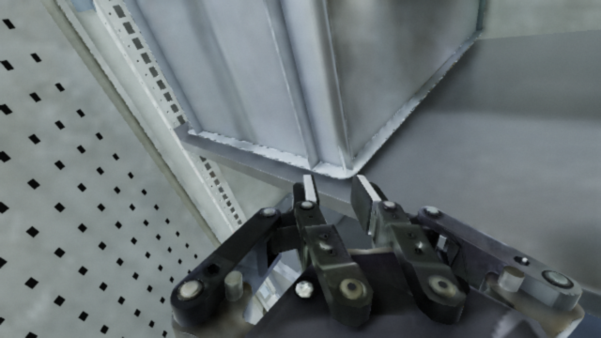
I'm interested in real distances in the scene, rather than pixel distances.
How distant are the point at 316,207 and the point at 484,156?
24.6 cm

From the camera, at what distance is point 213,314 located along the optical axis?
3.07 inches

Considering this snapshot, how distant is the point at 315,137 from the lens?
0.950ft

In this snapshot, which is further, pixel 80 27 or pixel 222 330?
pixel 80 27

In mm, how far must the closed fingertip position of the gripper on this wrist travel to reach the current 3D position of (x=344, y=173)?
116

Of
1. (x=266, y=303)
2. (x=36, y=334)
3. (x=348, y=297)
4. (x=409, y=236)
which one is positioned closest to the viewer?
(x=348, y=297)

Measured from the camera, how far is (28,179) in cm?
28.4

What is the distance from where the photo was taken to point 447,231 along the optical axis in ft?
0.356

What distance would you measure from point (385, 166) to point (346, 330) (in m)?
0.254

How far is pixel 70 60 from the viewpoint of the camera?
0.360 meters

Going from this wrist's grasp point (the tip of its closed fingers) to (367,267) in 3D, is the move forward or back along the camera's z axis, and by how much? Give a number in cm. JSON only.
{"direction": "back", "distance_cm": 8.1}

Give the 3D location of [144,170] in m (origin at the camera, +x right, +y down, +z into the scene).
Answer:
(-0.281, 0.003, 0.455)

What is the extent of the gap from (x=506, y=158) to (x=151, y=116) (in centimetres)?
57.6

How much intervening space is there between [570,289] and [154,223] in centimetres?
51.4

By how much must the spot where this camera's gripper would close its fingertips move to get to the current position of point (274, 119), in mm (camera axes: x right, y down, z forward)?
(-54, -75, 151)

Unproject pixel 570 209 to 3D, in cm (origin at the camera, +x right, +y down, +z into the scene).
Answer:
(21.5, 3.3, 20.2)

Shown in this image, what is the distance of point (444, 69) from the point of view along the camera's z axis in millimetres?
448

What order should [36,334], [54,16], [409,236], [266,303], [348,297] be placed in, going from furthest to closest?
1. [266,303]
2. [54,16]
3. [36,334]
4. [409,236]
5. [348,297]

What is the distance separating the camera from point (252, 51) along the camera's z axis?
0.275 metres

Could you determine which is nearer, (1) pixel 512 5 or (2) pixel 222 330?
(2) pixel 222 330

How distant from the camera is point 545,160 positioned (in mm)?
249

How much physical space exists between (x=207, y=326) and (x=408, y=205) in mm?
217

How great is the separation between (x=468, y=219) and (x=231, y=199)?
0.566 meters

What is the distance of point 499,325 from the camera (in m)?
0.070

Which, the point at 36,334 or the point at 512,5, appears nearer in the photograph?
the point at 36,334

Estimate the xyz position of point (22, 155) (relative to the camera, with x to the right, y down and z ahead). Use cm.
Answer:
(-31.1, -1.5, 28.3)

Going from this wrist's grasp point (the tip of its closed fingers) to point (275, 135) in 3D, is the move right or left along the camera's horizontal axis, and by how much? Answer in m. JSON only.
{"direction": "left", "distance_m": 0.055}
